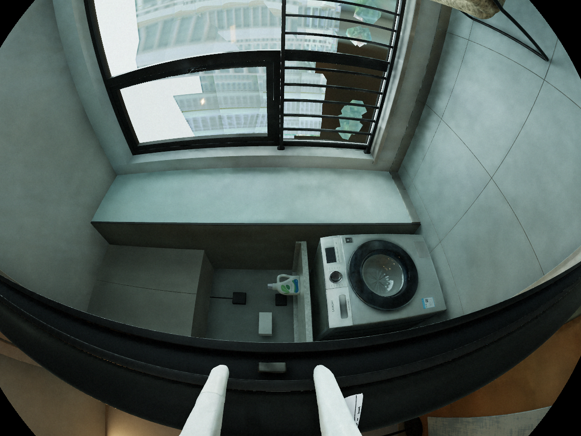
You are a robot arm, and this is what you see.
In camera coordinates, the white detergent bottle at column 291, row 289 has a depth of 6 feet.
Between the washing machine at column 385, row 277 and the long black bar at column 155, row 356, the distance is 4 feet.
From the camera's viewpoint, the closer of the point at column 203, row 337 and the long black bar at column 155, row 356 is the long black bar at column 155, row 356.
From the viewpoint of this photo, the point at column 207, row 265 is 6 feet away.
The washing machine at column 385, row 277 sits 4 feet from the camera.
